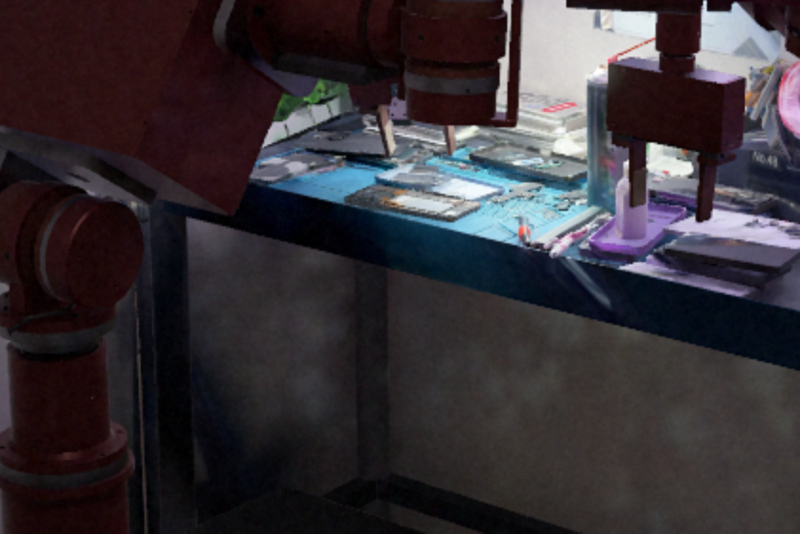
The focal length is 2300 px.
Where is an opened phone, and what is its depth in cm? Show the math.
Pixel: (432, 202)
Opposite edges: (350, 193), (474, 212)
Size in the image = √((474 - 350)² + (212 - 193)²) = 125 px
Physical size ≈ 16.1 cm
Depth = focal length × physical size / size in the image = 2300 × 16.1 / 125 = 296.2 cm
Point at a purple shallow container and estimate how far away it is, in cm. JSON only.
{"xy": [662, 211], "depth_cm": 275.7}
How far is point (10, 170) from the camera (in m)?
2.309
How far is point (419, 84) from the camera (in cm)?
209.5
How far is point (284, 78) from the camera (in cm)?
224.7
